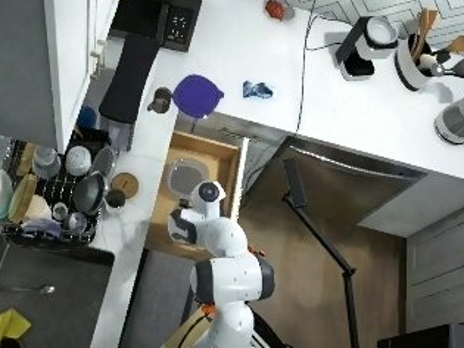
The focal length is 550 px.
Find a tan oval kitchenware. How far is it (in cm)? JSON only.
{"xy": [18, 211], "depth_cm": 168.1}
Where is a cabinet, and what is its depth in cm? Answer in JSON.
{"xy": [427, 246], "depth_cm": 272.8}
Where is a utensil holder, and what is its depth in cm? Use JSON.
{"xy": [408, 65], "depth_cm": 237.3}
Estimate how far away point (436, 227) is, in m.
2.682
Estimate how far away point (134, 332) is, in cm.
263.7
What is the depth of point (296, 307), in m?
2.837
